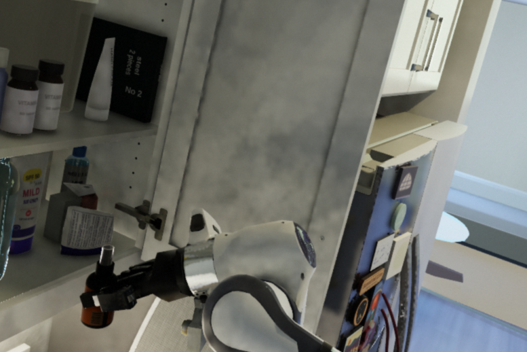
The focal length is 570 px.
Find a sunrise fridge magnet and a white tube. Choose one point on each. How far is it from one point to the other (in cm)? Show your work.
Sunrise fridge magnet: pixel (378, 290), depth ≈ 114.4 cm
White tube: pixel (98, 92), depth ≈ 105.3 cm
Offset in the image plane ≈ 65.9 cm
Depth offset = 114.4 - 105.3 = 9.1 cm
Total distance = √(offset in the image plane² + depth offset²) = √(65.9² + 9.1²) = 66.5 cm
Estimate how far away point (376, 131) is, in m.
1.382
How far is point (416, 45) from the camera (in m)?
1.374
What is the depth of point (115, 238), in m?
1.180
